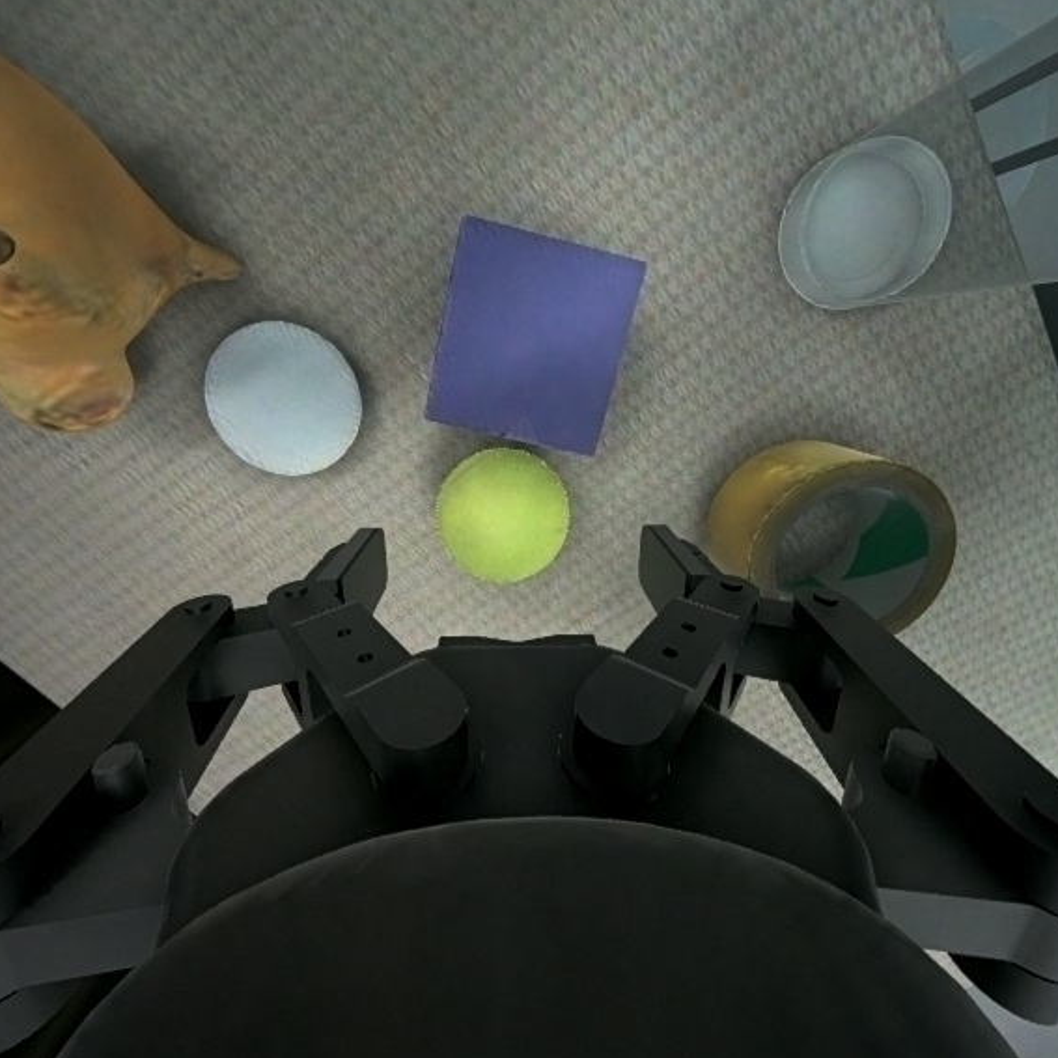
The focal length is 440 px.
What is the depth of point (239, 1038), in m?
0.02
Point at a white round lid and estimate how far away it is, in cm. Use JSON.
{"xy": [310, 403], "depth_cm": 22.4}
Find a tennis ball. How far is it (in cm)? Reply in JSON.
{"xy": [501, 532], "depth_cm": 19.1}
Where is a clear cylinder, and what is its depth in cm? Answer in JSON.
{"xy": [976, 163], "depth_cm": 12.7}
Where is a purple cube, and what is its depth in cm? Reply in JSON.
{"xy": [506, 381], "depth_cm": 16.8}
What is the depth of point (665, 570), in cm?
12.6
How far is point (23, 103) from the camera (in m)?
0.14
